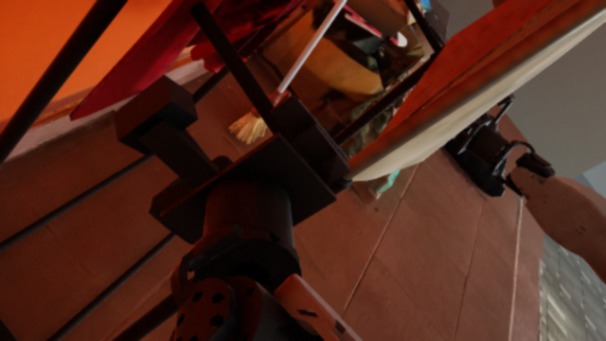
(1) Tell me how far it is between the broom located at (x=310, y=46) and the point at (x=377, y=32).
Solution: 0.35 m.
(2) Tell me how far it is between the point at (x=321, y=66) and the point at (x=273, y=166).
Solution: 1.50 m.
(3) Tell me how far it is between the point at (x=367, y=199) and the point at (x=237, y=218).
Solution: 1.55 m.
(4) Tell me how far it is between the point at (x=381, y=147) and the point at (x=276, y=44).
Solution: 1.46 m.
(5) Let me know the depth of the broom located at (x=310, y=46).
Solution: 1.49 m.
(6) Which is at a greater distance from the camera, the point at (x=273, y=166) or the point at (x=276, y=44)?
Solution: The point at (x=276, y=44).
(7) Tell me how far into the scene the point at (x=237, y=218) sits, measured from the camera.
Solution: 0.32 m.
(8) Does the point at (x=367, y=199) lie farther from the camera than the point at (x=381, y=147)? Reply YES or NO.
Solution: YES.
